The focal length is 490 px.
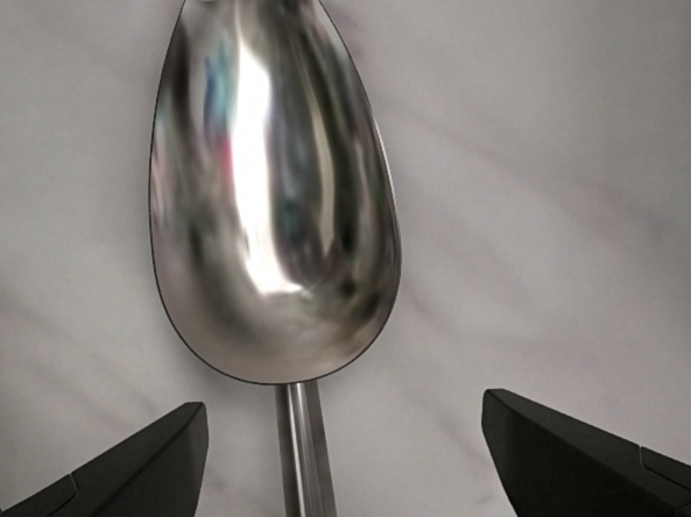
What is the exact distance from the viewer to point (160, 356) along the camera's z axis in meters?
0.227

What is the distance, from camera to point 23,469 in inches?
8.62

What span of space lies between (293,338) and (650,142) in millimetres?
225

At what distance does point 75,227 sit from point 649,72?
0.311 metres

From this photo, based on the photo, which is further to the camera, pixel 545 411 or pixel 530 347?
pixel 530 347

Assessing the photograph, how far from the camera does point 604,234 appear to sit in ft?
0.901

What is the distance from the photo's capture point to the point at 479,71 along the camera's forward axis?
265 millimetres

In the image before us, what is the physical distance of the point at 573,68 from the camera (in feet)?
0.903

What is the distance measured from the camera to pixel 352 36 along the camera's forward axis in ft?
0.827

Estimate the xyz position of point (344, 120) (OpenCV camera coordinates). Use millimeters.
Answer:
(-1, -62, 226)

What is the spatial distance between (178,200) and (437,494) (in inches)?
7.66

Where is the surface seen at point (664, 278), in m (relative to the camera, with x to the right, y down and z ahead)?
(0.178, 0.012, 0.281)

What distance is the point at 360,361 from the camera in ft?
0.806

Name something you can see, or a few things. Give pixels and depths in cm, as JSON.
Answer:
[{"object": "stainless steel scoop", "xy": [239, 215], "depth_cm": 23.4}]

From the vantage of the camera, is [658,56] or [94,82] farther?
[658,56]

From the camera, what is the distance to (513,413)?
3.64 inches

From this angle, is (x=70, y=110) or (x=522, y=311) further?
(x=522, y=311)

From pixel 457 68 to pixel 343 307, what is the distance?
13.9cm
